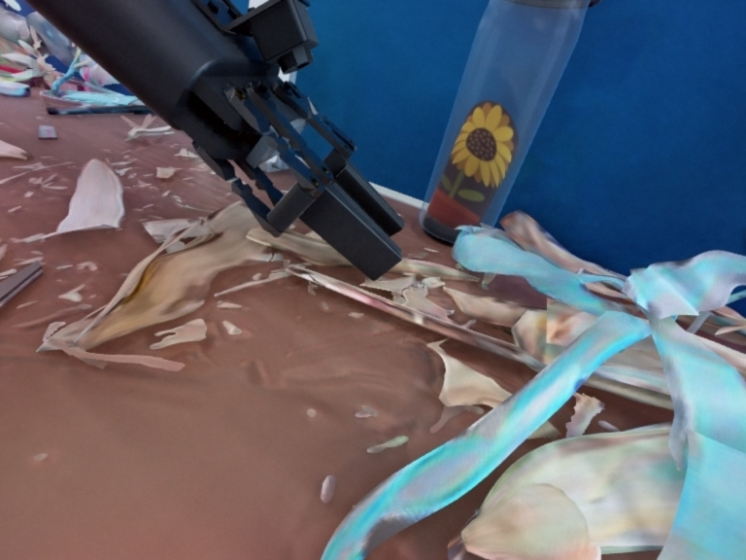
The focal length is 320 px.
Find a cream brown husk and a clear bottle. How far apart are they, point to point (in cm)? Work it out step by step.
Cream brown husk: at (146, 303), depth: about 14.1 cm
Clear bottle: at (545, 37), depth: about 18.1 cm
Offset in the image plane: about 24.6 cm
Depth offset = 18.1 - 14.1 = 4.0 cm
Distance = sqrt(offset in the image plane^2 + depth offset^2) = sqrt(24.6^2 + 4.0^2) = 24.9 cm
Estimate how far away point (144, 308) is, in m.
0.139
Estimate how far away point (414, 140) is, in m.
0.316
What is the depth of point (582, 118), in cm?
24.6
